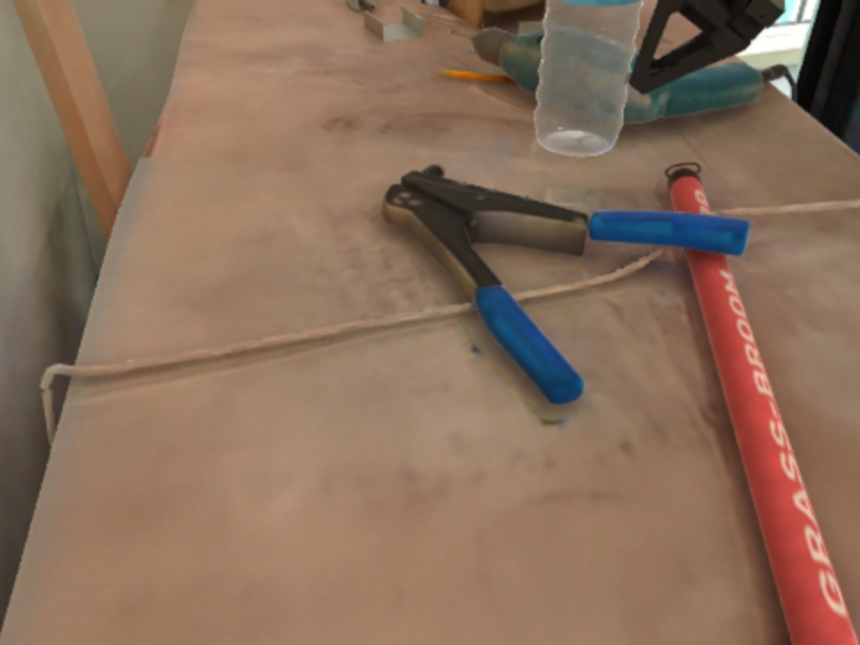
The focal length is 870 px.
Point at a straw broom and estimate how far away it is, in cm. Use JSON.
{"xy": [787, 545], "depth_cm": 37.6}
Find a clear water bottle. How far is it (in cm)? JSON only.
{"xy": [586, 38], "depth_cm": 67.7}
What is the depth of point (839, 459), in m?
0.449
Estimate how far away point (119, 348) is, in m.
0.528
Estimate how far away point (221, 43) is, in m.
0.991
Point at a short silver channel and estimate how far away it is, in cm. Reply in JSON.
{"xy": [402, 31], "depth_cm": 102.3}
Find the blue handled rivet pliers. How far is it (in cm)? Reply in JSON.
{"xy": [455, 203], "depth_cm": 62.3}
